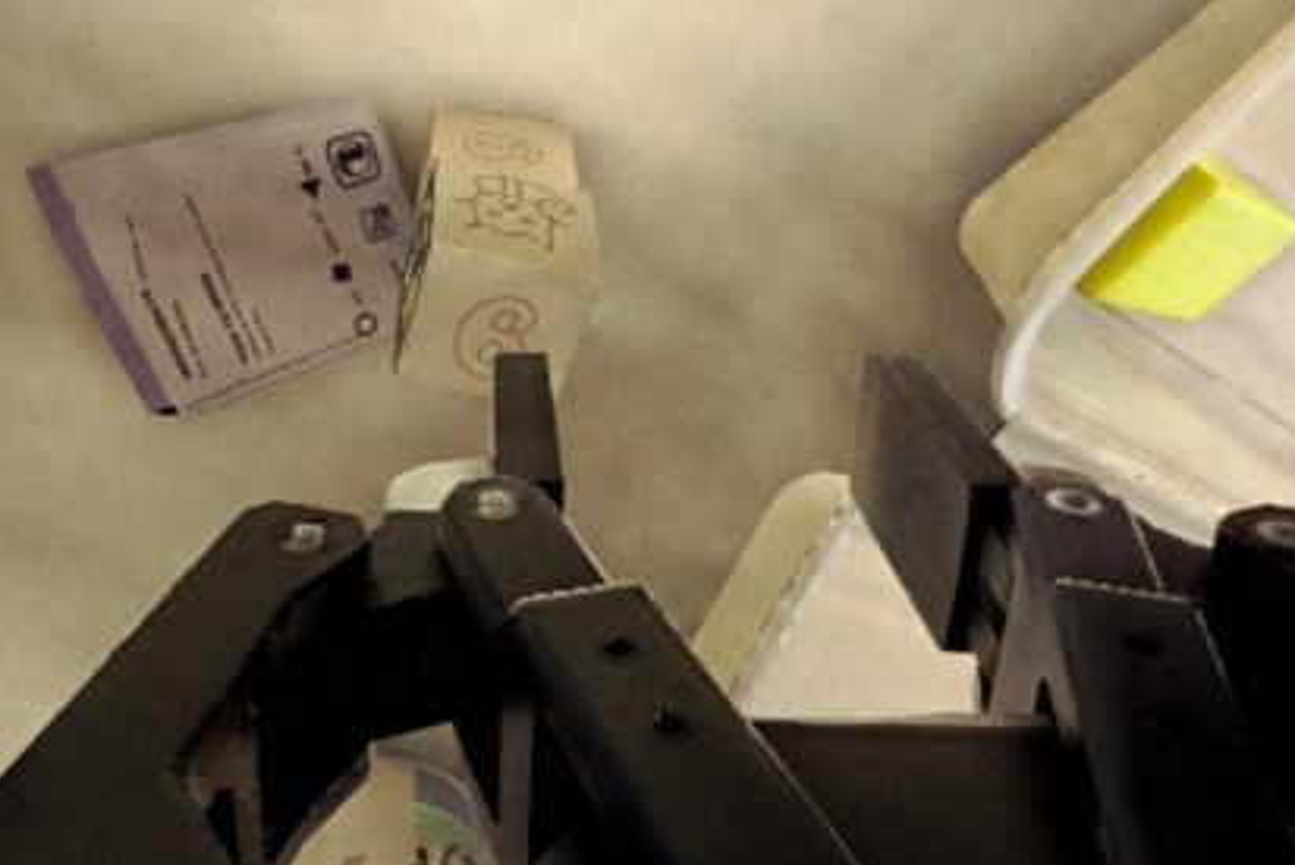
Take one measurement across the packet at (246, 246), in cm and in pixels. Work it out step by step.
True size: about 7.8 cm
Edges: (88, 304), (404, 190)
Size in the image = sqrt((404 - 88)^2 + (304 - 190)^2) = 336 px
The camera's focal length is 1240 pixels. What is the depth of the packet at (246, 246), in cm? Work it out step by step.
Depth = focal length * true size / size in the image = 1240 * 7.8 / 336 = 28.8 cm
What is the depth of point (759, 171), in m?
0.267
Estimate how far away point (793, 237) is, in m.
0.277
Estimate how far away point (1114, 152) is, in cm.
20.9
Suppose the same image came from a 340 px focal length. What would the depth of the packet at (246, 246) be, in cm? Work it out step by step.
Depth = focal length * true size / size in the image = 340 * 7.8 / 336 = 7.9 cm
